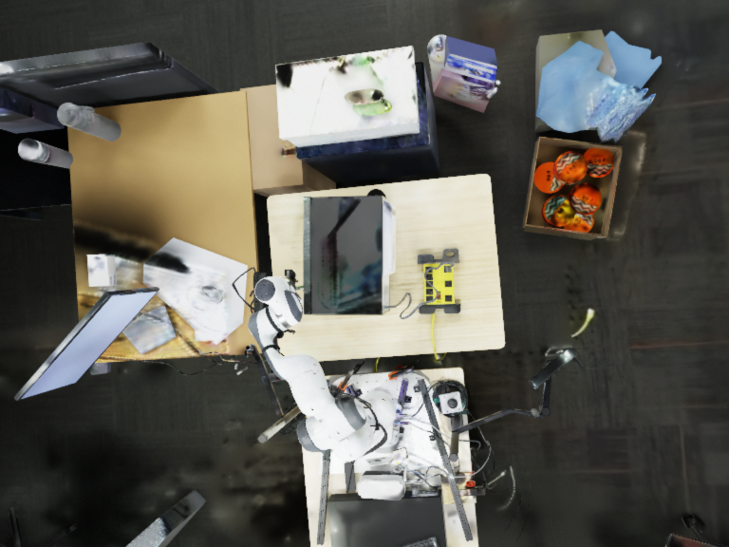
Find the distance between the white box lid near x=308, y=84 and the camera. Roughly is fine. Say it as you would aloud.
two hundred fifty-one centimetres
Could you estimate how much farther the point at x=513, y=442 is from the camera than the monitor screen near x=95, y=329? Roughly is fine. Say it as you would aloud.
eighty-seven centimetres
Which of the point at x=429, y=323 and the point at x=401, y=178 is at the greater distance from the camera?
the point at x=401, y=178
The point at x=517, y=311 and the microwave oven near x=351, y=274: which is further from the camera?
the point at x=517, y=311
